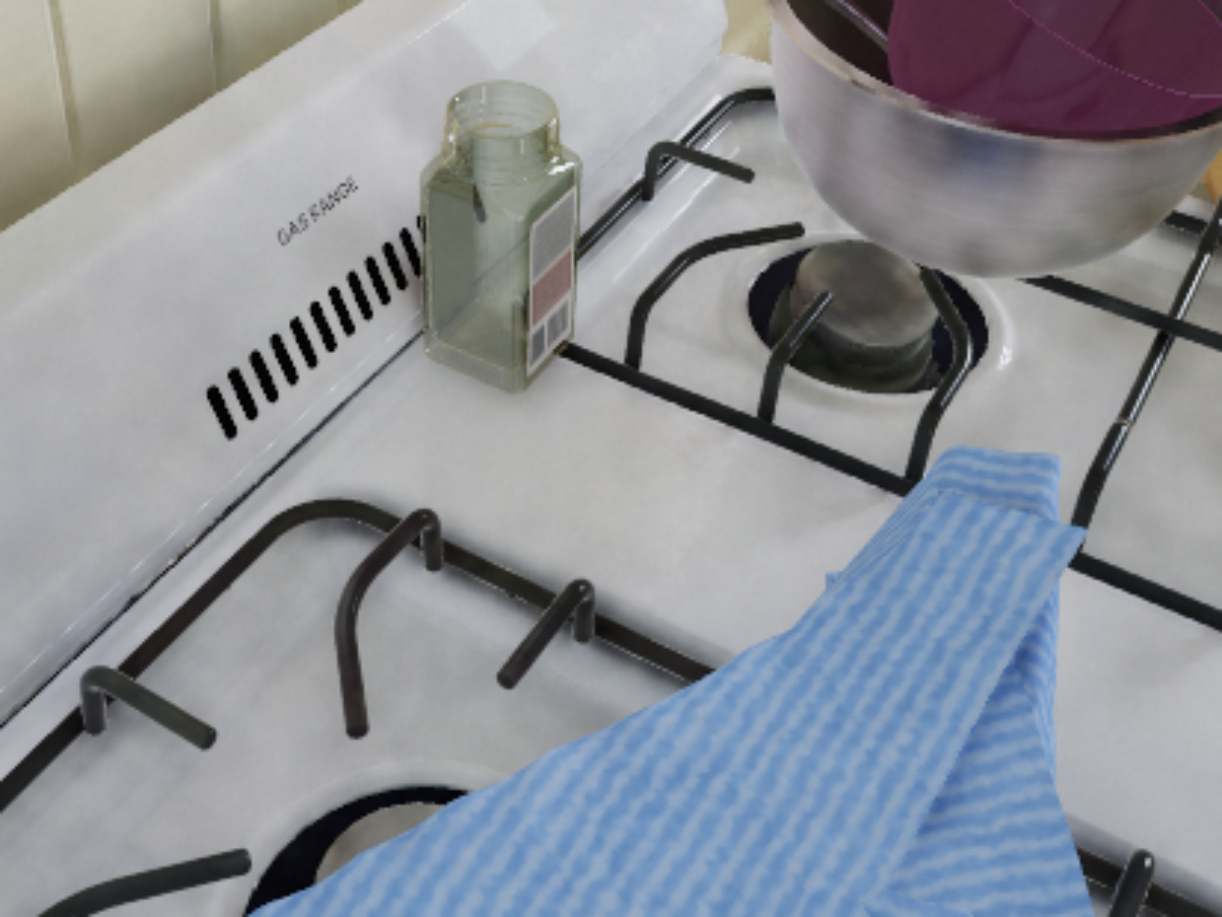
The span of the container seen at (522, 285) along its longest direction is 115 mm.
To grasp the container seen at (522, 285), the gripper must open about 59 mm.
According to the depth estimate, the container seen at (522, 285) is 566 mm from the camera.
